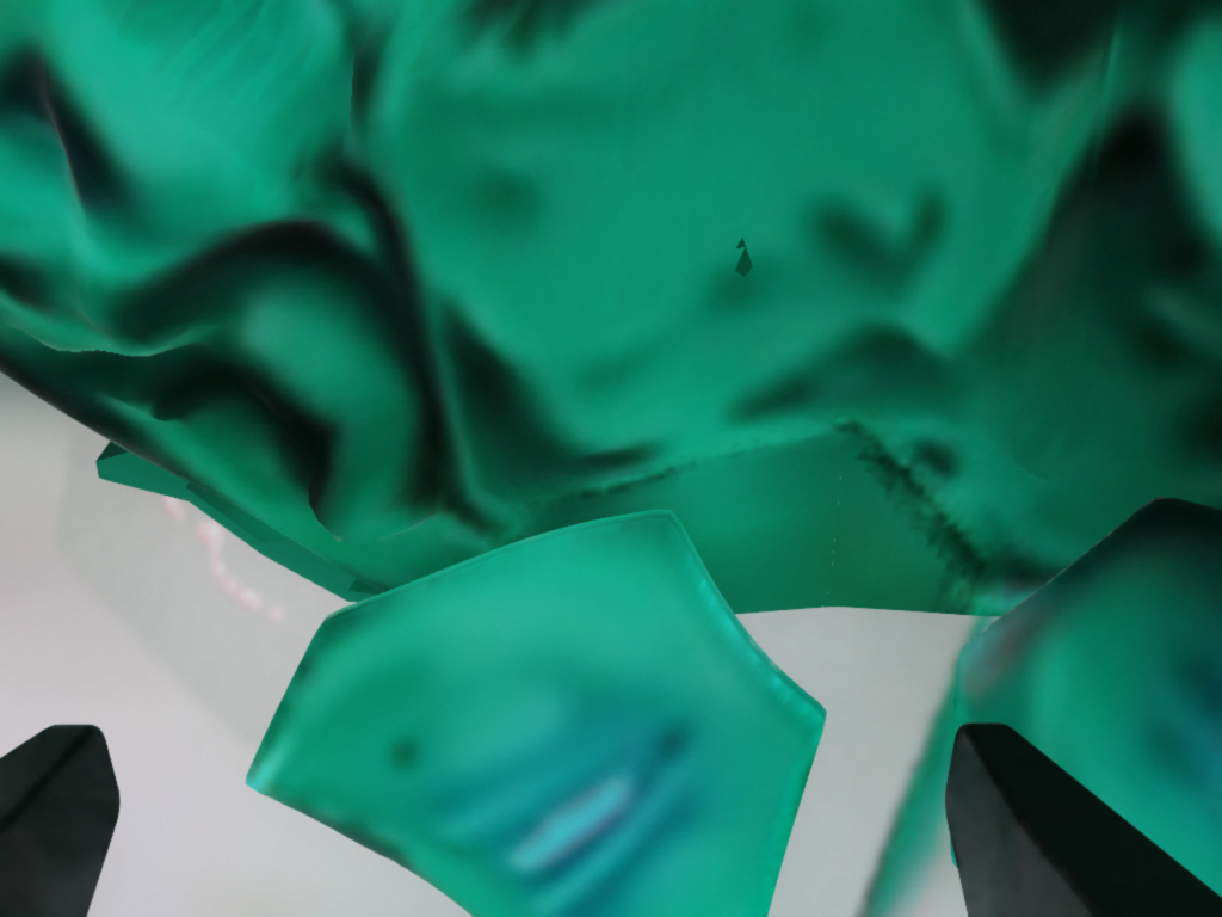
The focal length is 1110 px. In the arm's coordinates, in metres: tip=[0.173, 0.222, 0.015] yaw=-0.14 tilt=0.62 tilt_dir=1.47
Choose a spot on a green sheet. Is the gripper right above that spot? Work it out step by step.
Green sheet: pixel (593, 757)
Where the gripper would land: (552, 742)
Offset right in the picture ≈ 0.005 m
Offset up in the picture ≈ -0.001 m
Picture right, in the arm's axes = (cos(yaw), sin(yaw)) = (cos(-0.14), sin(-0.14)) = (0.990, -0.140)
Picture up, in the arm's axes = (-sin(yaw), cos(yaw)) = (0.140, 0.990)
Move = offset right × picture right + offset up × picture up = 0.005 × (0.990, -0.140) + (-0.001) × (0.140, 0.990) = (0.005, -0.002) m
Goal = tip + move = (0.173, 0.222) + (0.005, -0.002) = (0.178, 0.220) m
Length of the move = √(0.005² + (-0.002)²) = 0.005 m
Lined up (within 0.02 m)? 0.005 < 0.02, so yes
